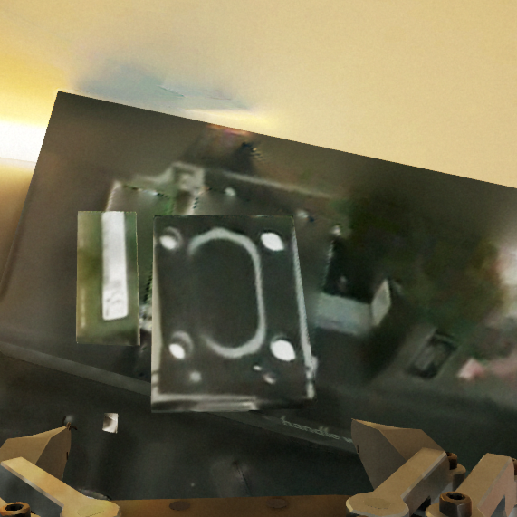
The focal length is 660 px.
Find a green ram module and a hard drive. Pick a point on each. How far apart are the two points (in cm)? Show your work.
Green ram module: at (110, 254), depth ≈ 30.8 cm
Hard drive: at (239, 298), depth ≈ 29.9 cm
Difference across the image ≈ 6.3 cm
Depth difference = 30.8 − 29.9 = 0.9 cm
Straight-line distance = √(difference across the image² + depth difference²) = √(6.3² + 0.9²) = 6.4 cm
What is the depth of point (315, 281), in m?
0.30
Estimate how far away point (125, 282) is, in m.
0.30
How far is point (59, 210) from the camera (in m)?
0.32
